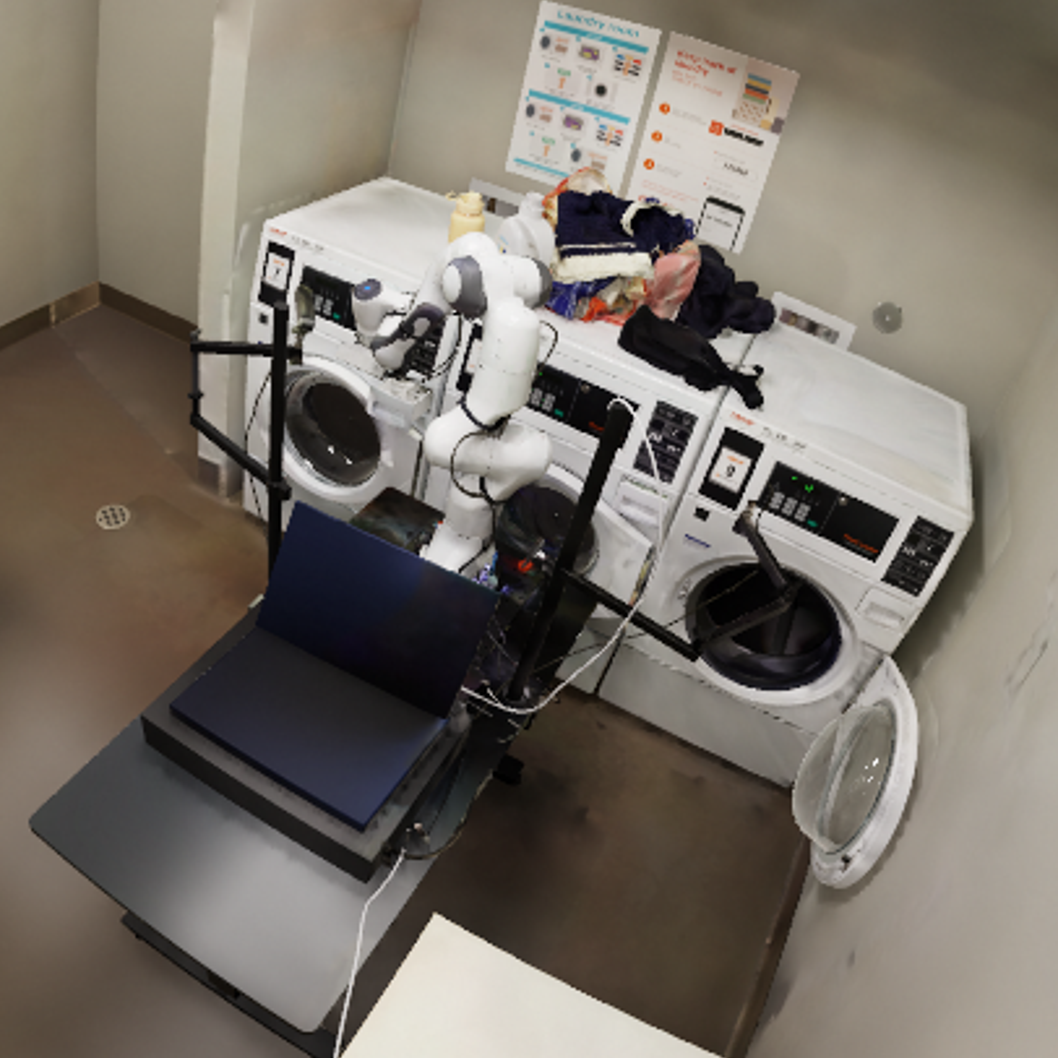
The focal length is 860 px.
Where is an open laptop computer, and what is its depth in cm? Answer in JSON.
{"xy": [379, 621], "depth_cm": 146.2}
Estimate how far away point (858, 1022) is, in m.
1.243
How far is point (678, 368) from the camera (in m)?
2.051
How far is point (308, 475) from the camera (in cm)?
269.9
